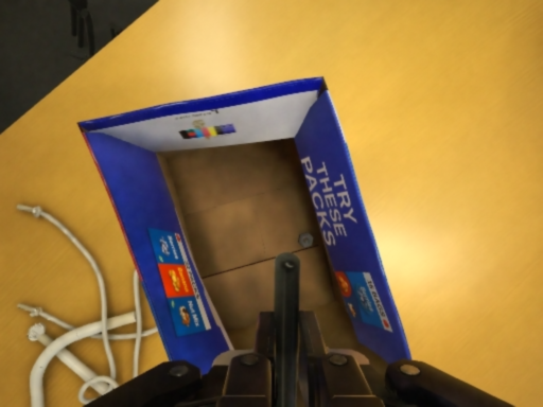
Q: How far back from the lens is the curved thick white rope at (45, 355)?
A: 17.5 inches
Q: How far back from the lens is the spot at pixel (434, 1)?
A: 19.0 inches
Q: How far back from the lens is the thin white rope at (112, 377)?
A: 18.1 inches
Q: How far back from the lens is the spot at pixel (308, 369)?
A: 4.5 inches
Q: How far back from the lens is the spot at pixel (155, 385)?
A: 3.7 inches
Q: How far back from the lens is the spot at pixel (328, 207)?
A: 11.6 inches
